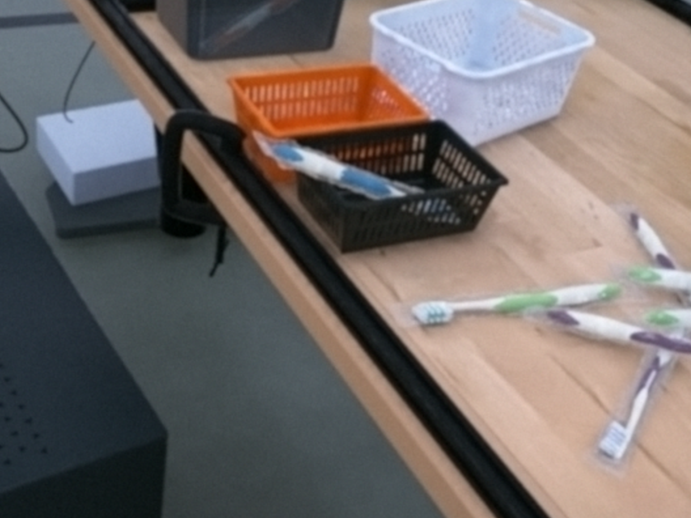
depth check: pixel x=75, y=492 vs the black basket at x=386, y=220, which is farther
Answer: pixel x=75, y=492
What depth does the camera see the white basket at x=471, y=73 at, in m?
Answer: 0.973
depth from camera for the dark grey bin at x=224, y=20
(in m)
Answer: 1.088
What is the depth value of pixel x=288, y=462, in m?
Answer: 1.693
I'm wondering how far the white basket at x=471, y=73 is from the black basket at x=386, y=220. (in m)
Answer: 0.198
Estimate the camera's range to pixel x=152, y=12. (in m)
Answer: 1.198
